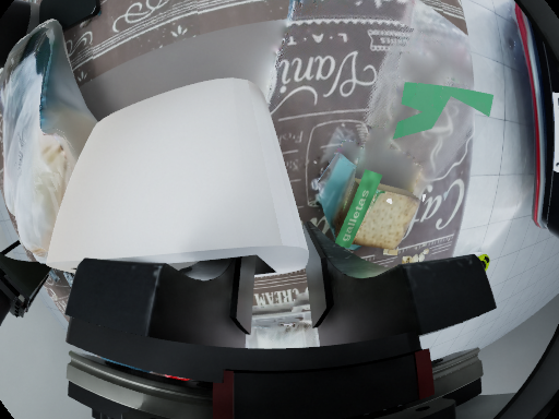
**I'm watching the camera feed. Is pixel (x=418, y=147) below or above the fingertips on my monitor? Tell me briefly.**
Pixel (x=418, y=147) appears above the fingertips in the picture.

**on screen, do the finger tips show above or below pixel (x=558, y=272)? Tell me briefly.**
In the image, the finger tips are above pixel (x=558, y=272).

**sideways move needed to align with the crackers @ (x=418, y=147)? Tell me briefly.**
Best guess: 117 mm to the right.

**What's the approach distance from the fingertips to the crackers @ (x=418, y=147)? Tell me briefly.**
58 mm from the fingertips.

